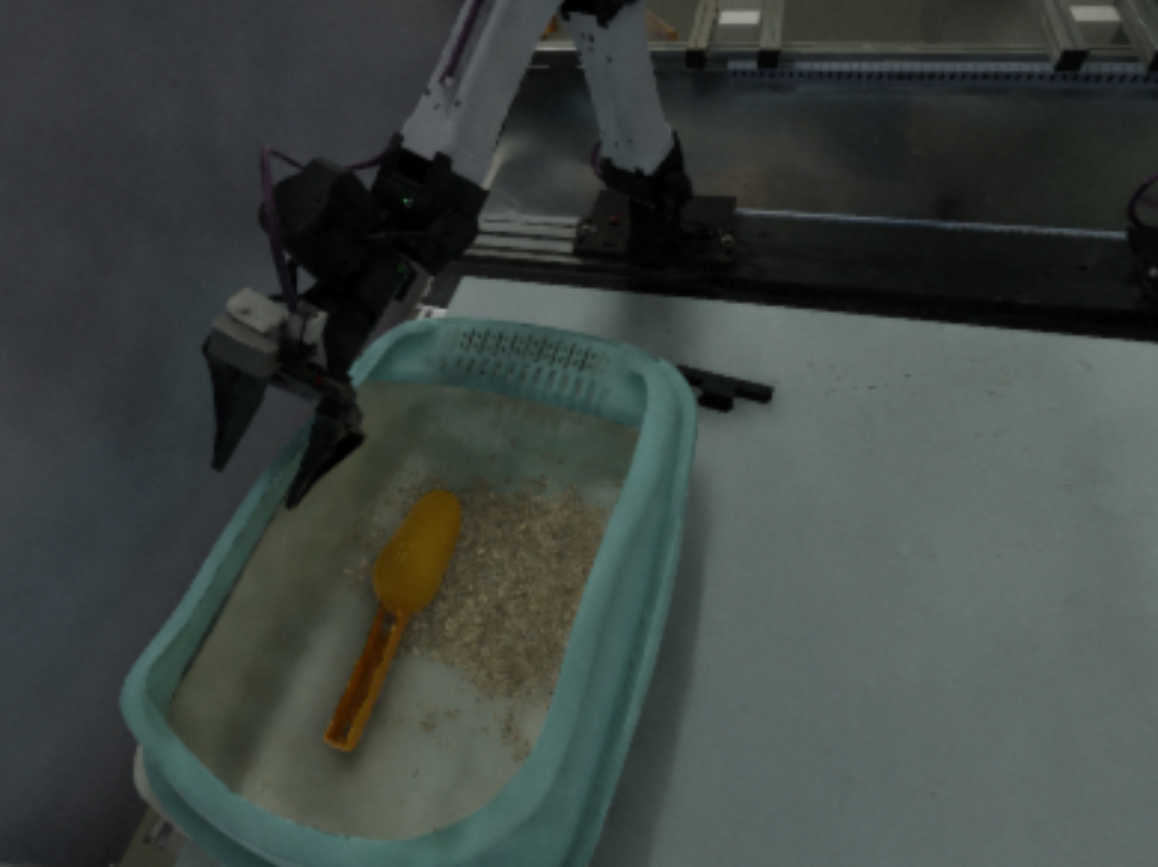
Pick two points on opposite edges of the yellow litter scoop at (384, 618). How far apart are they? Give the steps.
True size: about 22.6 cm
Endpoints: (323, 741), (448, 493)
Apparent size = sqrt((448 - 323)^2 + (741 - 493)^2) = 278 px
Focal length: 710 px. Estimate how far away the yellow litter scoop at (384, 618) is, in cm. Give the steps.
Distance from the camera = focal length * true size / apparent size = 710 * 22.6 / 278 = 57.7 cm
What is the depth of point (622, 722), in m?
0.454
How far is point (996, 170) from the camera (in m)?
0.916
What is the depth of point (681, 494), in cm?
55.6
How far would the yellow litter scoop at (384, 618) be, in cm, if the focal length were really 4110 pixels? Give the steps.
Distance from the camera = focal length * true size / apparent size = 4110 * 22.6 / 278 = 334.1 cm
